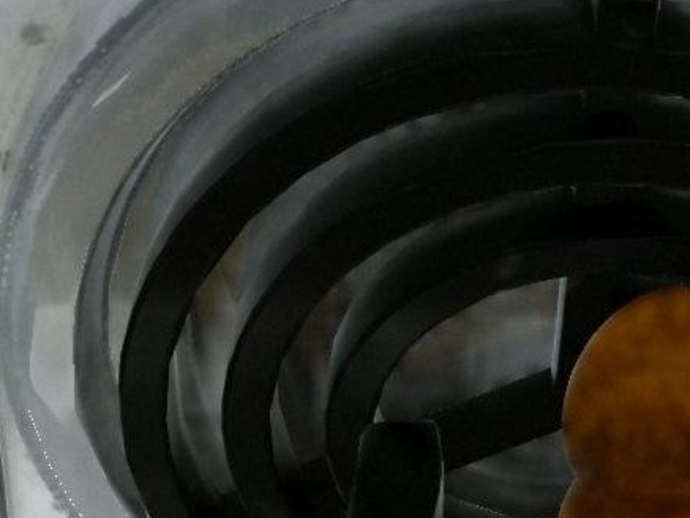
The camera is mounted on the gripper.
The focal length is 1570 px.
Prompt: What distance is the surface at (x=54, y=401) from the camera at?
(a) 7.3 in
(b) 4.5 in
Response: a

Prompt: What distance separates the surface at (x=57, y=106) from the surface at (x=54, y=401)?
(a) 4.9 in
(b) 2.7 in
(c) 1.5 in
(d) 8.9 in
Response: c

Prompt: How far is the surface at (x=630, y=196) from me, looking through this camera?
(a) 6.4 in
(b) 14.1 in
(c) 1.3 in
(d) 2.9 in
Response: a

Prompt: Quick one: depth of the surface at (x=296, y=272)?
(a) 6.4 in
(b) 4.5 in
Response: a

